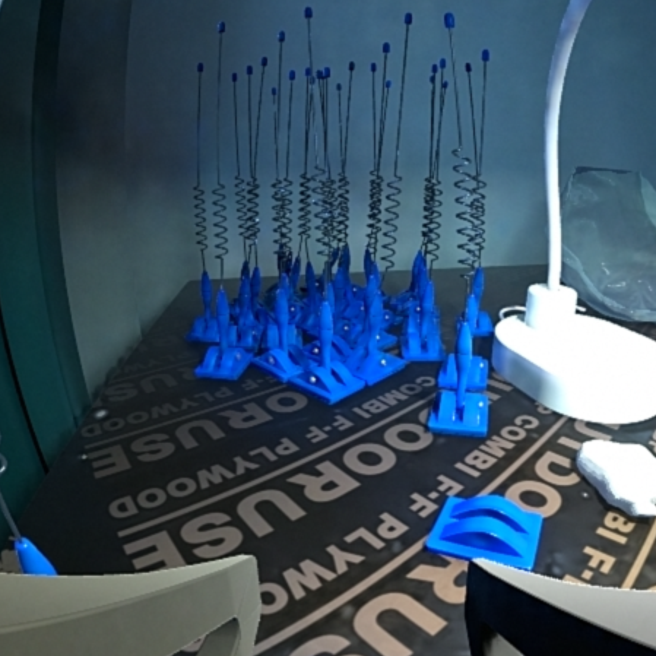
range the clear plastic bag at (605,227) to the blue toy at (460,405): 35.4 cm.
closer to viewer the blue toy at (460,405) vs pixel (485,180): The blue toy at (460,405).
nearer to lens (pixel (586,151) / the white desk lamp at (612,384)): The white desk lamp at (612,384).
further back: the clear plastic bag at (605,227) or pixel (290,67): Pixel (290,67).
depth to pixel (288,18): 53.2 cm.
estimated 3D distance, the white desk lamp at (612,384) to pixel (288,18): 62.3 cm.
